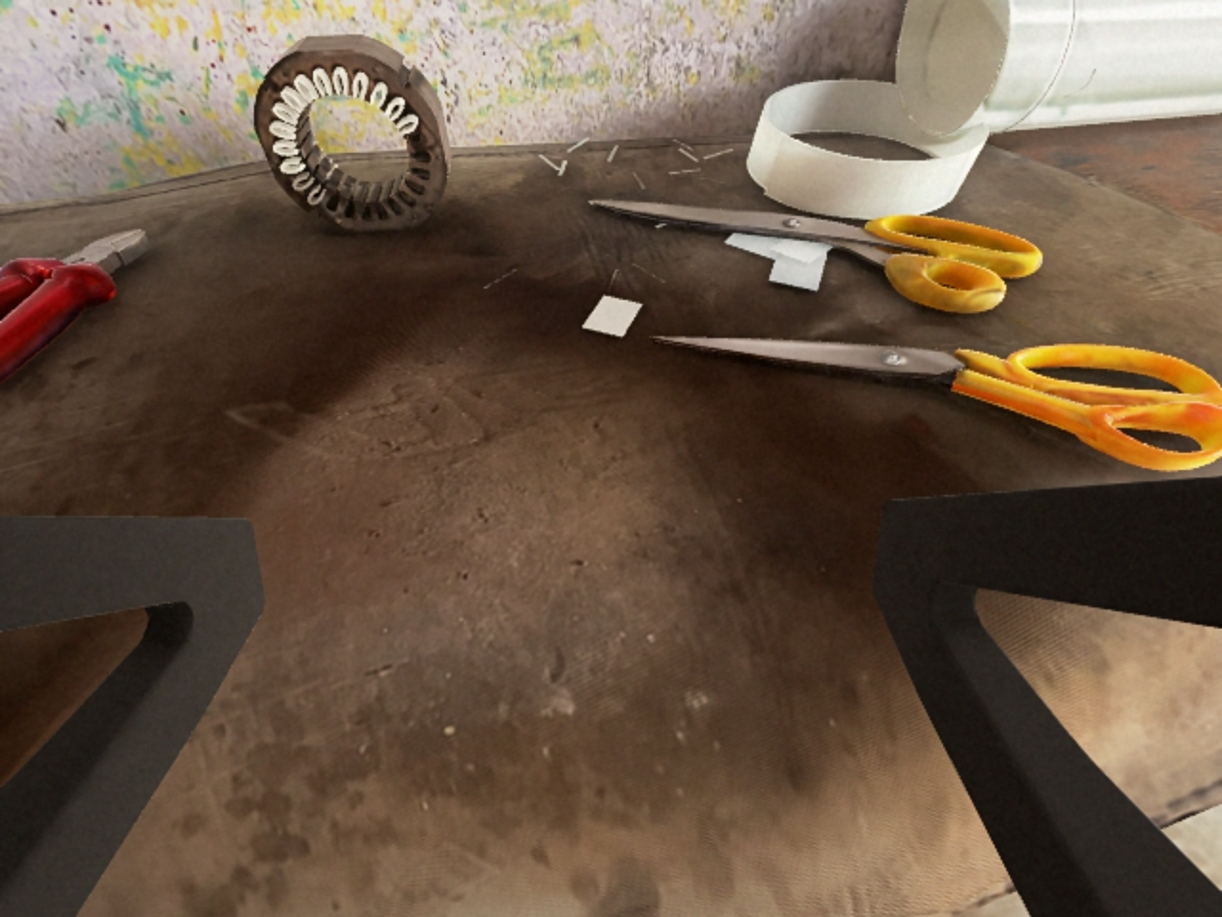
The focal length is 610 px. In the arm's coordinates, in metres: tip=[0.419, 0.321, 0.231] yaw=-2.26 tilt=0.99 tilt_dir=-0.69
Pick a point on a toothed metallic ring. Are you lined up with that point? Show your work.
Toothed metallic ring: at (287, 161)
Where the gripper would land if lowered straight down: (595, 813)
Error right in the image ≈ -0.173 m
Error up in the image ≈ 0.302 m
Image right, in the arm's axes = (cos(yaw), sin(yaw)) = (cos(-2.26), sin(-2.26)) = (-0.636, -0.772)
Image up, in the arm's axes = (-sin(yaw), cos(yaw)) = (0.772, -0.636)
Move = error right × image right + error up × image up = -0.173 × (-0.636, -0.772) + 0.302 × (0.772, -0.636) = (0.343, -0.059) m
New position = tip + move = (0.419, 0.321) + (0.343, -0.059) = (0.762, 0.262) m
Length of the move = √(0.343² + (-0.059)²) = 0.348 m
Lined up (within 0.02 m)? 0.348 ≥ 0.02, so no
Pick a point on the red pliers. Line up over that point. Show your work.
Red pliers: at (73, 279)
Where the gripper would land if lowered straight down: (595, 813)
Error right in the image ≈ -0.270 m
Error up in the image ≈ 0.231 m
Image right, in the arm's axes = (cos(yaw), sin(yaw)) = (cos(-2.26), sin(-2.26)) = (-0.636, -0.772)
Image up, in the arm's axes = (-sin(yaw), cos(yaw)) = (0.772, -0.636)
Move = error right × image right + error up × image up = -0.270 × (-0.636, -0.772) + 0.231 × (0.772, -0.636) = (0.350, 0.062) m
New position = tip + move = (0.419, 0.321) + (0.350, 0.062) = (0.769, 0.383) m
Length of the move = √(0.350² + 0.062²) = 0.355 m
Lined up before moving (within 0.02 m)? 0.355 ≥ 0.02, so no
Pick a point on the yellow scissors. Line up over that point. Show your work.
Yellow scissors: at (1081, 407)
Where the gripper would land if lowered straight down: (595, 813)
Error right in the image ≈ 0.203 m
Error up in the image ≈ 0.136 m
Image right, in the arm's axes = (cos(yaw), sin(yaw)) = (cos(-2.26), sin(-2.26)) = (-0.636, -0.772)
Image up, in the arm's axes = (-sin(yaw), cos(yaw)) = (0.772, -0.636)
Move = error right × image right + error up × image up = 0.203 × (-0.636, -0.772) + 0.136 × (0.772, -0.636) = (-0.024, -0.243) m
New position = tip + move = (0.419, 0.321) + (-0.024, -0.243) = (0.395, 0.078) m
Length of the move = √((-0.024)² + (-0.243)²) = 0.244 m
Lined up before moving (within 0.02 m)? 0.244 ≥ 0.02, so no
